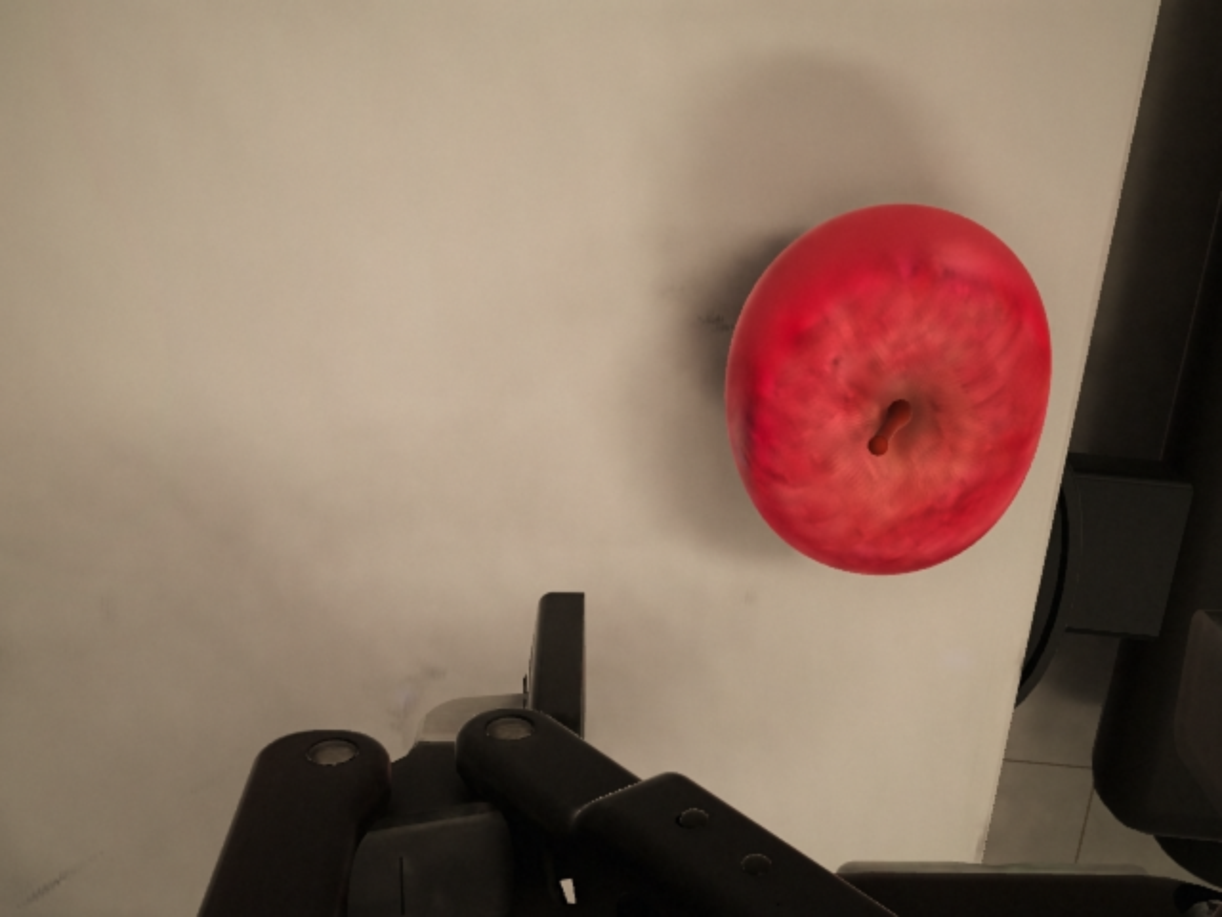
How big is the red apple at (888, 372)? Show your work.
Physical size ≈ 7.4 cm
Endpoints: (888, 204), (888, 575)
Apparent size = 575 - 204 = 371 px
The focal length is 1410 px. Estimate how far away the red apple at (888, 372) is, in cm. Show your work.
Distance from the camera = focal length * physical size / apparent size = 1410 * 7.4 / 371 = 28.1 cm
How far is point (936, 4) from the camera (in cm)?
30.9
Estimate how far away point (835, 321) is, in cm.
26.9
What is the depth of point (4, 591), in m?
0.36
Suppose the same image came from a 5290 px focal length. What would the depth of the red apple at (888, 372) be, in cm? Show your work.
Distance from the camera = focal length * physical size / apparent size = 5290 * 7.4 / 371 = 105.5 cm
